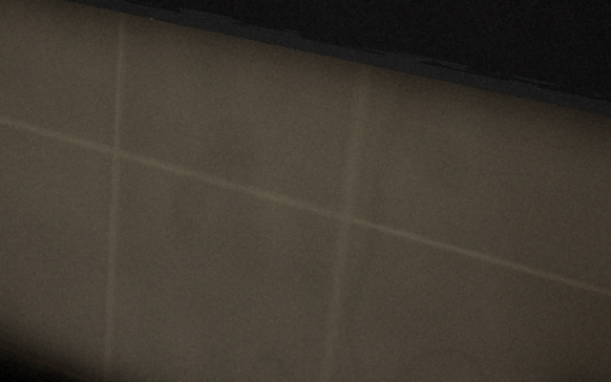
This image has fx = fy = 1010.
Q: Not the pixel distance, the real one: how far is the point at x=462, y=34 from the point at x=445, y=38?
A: The distance is about 1.9 cm.
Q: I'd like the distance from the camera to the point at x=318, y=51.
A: I'd estimate 108.7 cm.
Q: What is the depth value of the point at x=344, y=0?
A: Maybe 105.8 cm.
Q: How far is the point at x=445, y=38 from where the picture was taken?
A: Maybe 101.7 cm.
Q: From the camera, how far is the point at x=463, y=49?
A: About 101.1 cm.
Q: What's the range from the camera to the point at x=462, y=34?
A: The point at x=462, y=34 sits about 100.7 cm away.
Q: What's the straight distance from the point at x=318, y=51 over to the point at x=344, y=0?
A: I get 6.3 cm.
